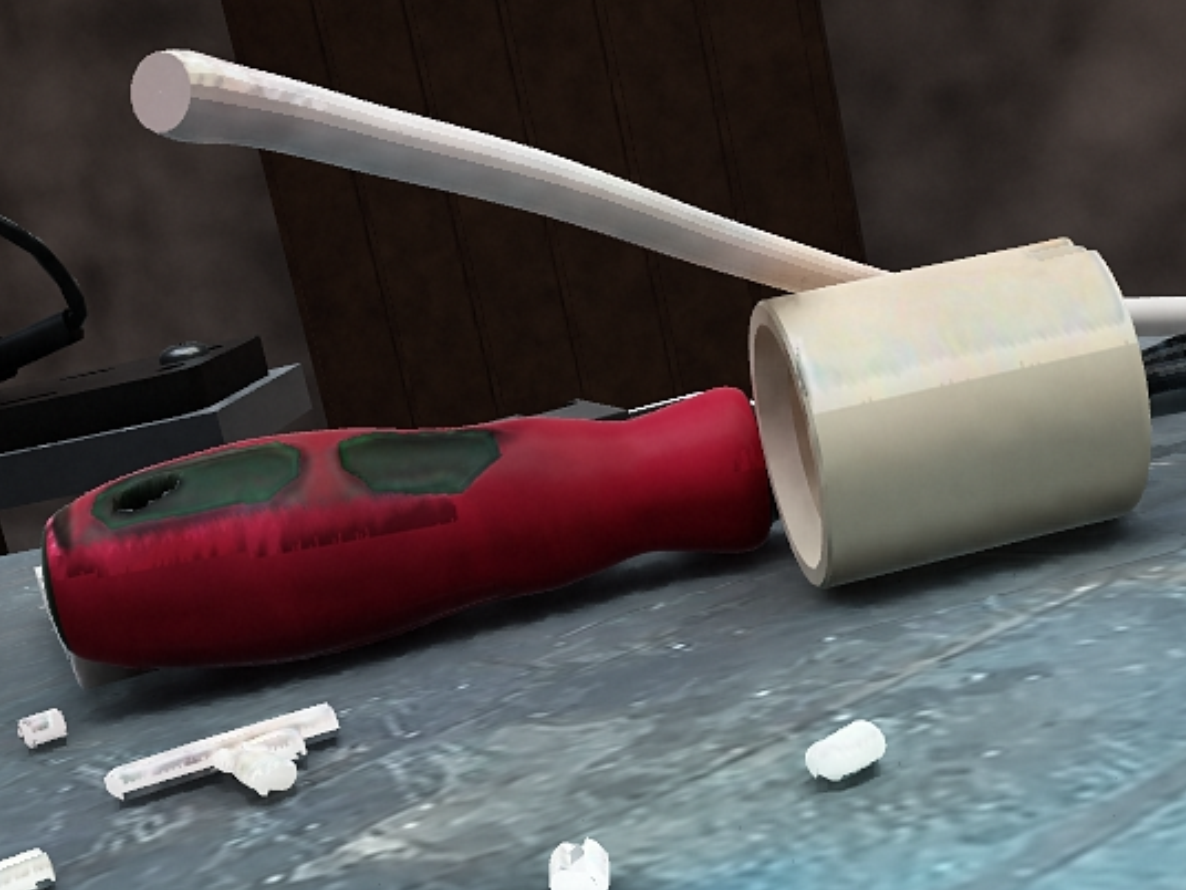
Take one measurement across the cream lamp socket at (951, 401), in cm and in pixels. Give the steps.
Physical size ≈ 3.3 cm
Opposite edges: (924, 267), (982, 548)
Apparent size = √((982 - 924)² + (548 - 267)²) = 287 px
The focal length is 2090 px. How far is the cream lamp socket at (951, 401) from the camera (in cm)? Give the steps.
Depth = focal length × physical size / apparent size = 2090 × 3.3 / 287 = 24.0 cm
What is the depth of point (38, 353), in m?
0.50
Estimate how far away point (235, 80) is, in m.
0.16
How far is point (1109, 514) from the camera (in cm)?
24.9
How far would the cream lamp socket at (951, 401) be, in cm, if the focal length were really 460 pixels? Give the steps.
Depth = focal length × physical size / apparent size = 460 × 3.3 / 287 = 5.3 cm
